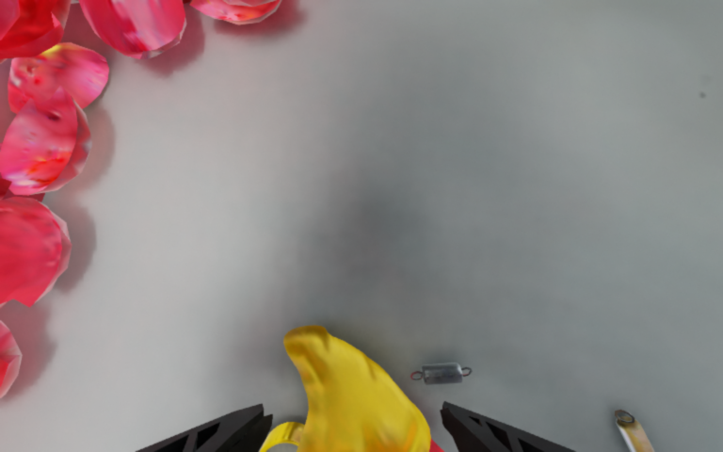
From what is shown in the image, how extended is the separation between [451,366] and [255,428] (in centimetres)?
7.5

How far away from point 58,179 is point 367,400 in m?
0.158

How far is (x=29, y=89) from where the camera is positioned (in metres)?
0.109

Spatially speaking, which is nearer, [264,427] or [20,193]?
[264,427]

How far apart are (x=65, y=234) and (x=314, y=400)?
12.9 centimetres

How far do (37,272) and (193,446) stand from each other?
0.388ft

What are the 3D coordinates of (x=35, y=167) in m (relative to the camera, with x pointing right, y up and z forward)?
(-0.151, 0.027, 0.112)

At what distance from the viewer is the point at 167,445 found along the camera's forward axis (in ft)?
0.203

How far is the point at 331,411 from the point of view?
0.097 m

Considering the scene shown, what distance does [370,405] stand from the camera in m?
0.097

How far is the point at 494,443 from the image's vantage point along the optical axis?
0.204 feet

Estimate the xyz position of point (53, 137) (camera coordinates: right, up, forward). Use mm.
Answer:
(-147, 42, 115)

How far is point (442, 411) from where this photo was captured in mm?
85

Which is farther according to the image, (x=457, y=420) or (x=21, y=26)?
(x=21, y=26)

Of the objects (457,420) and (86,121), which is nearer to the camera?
(457,420)

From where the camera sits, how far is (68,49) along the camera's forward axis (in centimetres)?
11.4

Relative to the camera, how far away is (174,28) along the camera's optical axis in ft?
0.351

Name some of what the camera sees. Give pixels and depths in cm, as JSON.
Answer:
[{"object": "small beige cylinder", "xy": [633, 441], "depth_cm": 9.7}]
